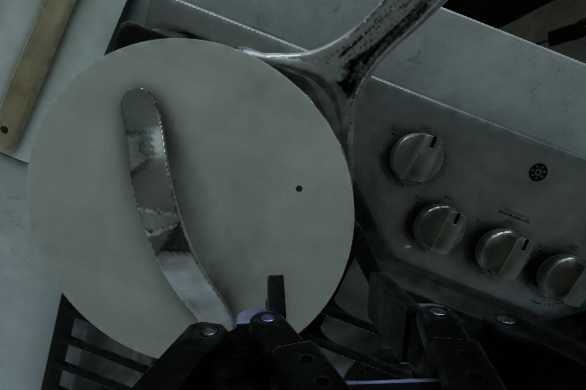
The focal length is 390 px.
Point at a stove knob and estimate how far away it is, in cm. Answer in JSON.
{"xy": [424, 161], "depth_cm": 31.5}
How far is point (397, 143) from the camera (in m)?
0.34
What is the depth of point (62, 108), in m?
0.22
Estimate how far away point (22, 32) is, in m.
0.36
